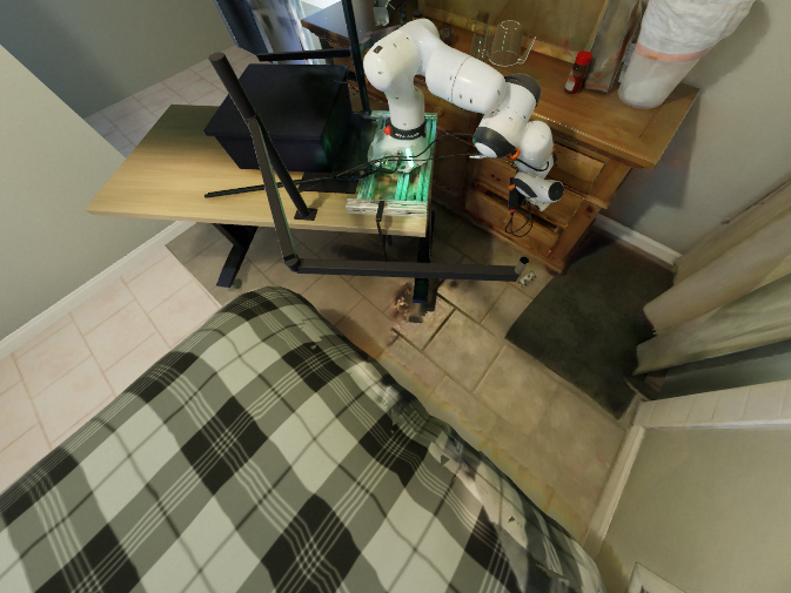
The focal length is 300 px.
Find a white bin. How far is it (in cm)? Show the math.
Location: (637, 93)
Endpoints: (653, 107), (660, 61)
Size in pixels = sqrt((660 - 653)**2 + (107 - 61)**2) = 47 px
True size ~ 16.2 cm
Distance from the camera = focal length * true size / size in pixels = 300 * 16.2 / 47 = 103.4 cm
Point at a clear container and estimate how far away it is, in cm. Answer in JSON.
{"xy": [503, 55], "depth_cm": 123.4}
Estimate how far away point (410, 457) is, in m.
0.734
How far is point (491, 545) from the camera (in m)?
0.645
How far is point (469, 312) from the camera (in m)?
1.634
